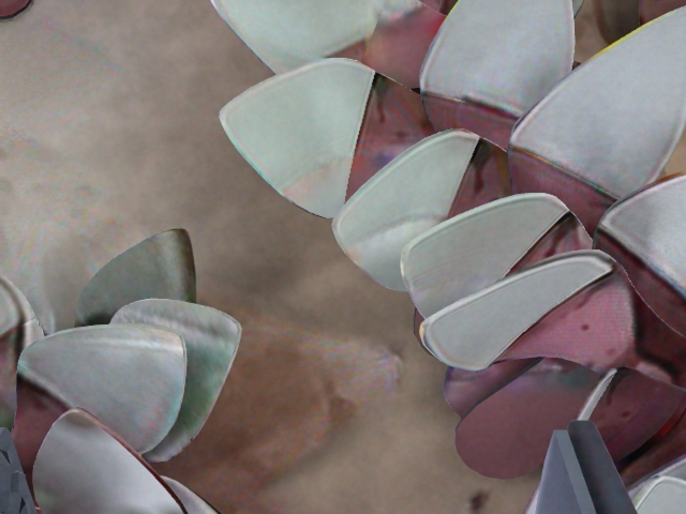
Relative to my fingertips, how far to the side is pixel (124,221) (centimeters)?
Maybe 13.5 centimeters left.
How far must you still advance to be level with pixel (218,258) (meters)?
About 0.320 meters, forward only.
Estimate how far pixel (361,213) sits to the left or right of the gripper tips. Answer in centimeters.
Should be 1.8 centimeters right.
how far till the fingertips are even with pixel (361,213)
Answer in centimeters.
20.9 centimeters from the fingertips.
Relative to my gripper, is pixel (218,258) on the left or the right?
My answer: left.
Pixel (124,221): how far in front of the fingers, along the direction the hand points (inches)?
It's 13.3 inches.
